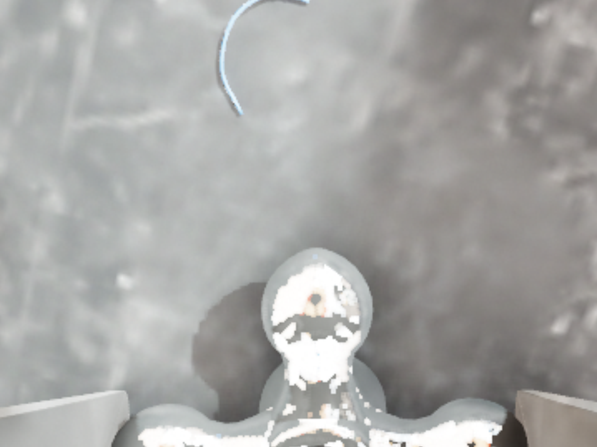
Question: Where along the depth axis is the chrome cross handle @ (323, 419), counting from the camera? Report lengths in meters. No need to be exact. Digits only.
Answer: 0.11

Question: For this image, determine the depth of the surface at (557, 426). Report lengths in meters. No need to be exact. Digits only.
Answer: 0.10

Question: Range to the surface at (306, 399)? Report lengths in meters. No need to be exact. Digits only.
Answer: 0.11

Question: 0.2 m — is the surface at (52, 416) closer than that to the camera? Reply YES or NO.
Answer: YES

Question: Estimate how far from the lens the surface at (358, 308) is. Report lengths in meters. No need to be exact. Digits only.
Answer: 0.10

